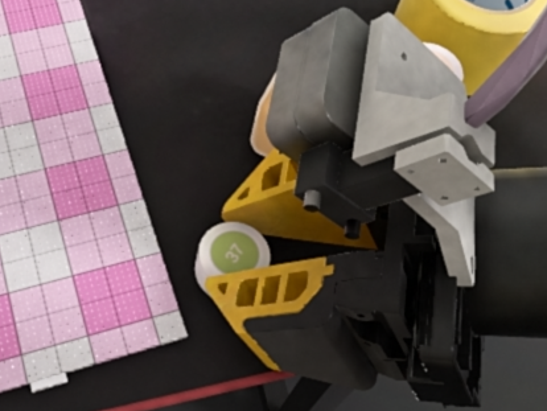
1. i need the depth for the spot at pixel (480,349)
approximately 28.1 cm
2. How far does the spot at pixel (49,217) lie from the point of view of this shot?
approximately 32.4 cm
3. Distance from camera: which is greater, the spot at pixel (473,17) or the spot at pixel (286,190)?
the spot at pixel (473,17)
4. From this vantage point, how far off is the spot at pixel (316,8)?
approximately 40.7 cm
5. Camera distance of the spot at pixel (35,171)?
approximately 33.4 cm
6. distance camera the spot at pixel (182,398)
approximately 30.1 cm
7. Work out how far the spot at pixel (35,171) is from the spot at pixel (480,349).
approximately 19.8 cm
